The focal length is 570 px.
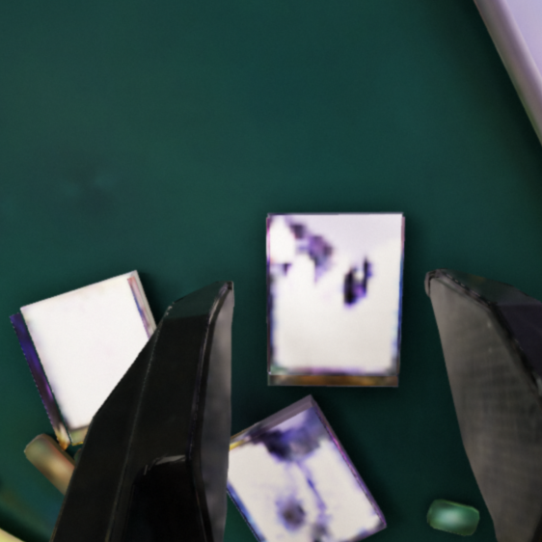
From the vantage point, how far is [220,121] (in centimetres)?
11.8

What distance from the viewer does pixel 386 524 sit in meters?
0.123

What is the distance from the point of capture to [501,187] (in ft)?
0.387

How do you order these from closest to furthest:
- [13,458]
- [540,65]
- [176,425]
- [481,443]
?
[176,425] < [481,443] < [540,65] < [13,458]

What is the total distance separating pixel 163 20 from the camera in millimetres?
116

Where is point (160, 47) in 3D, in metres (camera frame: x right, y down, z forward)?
(-0.022, -0.045, 0.117)

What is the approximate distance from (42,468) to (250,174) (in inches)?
3.18

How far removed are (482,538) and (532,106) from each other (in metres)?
0.093

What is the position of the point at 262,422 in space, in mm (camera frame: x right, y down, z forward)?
(-2, 33, 123)

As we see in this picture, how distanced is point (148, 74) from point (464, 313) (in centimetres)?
7.8

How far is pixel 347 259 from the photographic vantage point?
11.6 centimetres

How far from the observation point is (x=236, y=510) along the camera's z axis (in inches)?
5.07

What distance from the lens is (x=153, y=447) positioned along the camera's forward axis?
0.058 m

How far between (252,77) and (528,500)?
90 millimetres

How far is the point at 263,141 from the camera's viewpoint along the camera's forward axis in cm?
11.9

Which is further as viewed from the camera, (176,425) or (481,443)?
(481,443)

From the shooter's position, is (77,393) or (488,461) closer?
(488,461)

